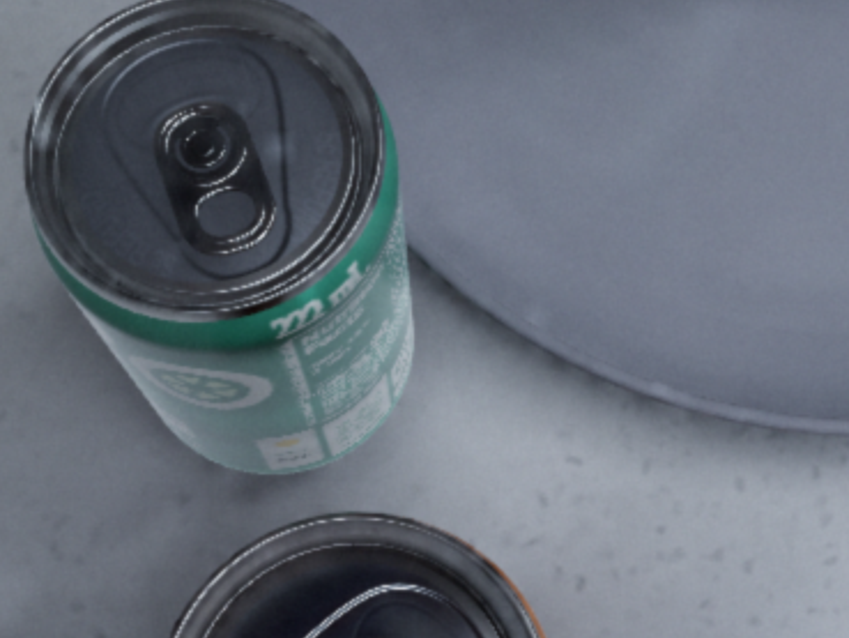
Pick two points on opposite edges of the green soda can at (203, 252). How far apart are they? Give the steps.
Actual span ≈ 5.5 cm
Endpoints: (96, 331), (388, 117)
Span in pixels = √((388 - 96)² + (331 - 117)²) = 362 px
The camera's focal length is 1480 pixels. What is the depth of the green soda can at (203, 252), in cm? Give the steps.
Depth = focal length × actual span / span in pixels = 1480 × 5.5 / 362 = 22.5 cm
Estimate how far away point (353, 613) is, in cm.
20.5
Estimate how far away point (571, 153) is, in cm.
33.5
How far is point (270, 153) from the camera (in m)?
0.224
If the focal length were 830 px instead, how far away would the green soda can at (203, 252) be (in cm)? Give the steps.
Depth = focal length × actual span / span in pixels = 830 × 5.5 / 362 = 12.6 cm
